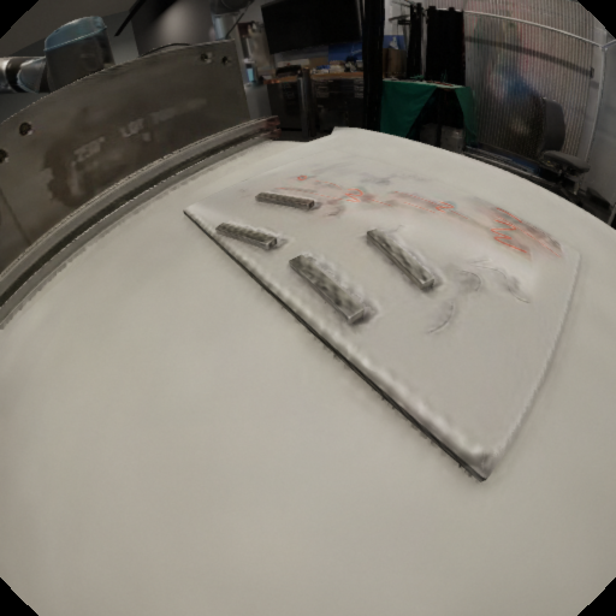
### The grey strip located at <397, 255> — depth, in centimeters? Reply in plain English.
The grey strip located at <397, 255> lies at roughly 15.2 cm from the camera.

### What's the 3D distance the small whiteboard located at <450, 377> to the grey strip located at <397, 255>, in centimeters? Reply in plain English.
Going straight from the small whiteboard located at <450, 377> to the grey strip located at <397, 255> covers 7.5 cm.

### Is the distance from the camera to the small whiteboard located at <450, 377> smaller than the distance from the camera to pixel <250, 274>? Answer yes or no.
yes

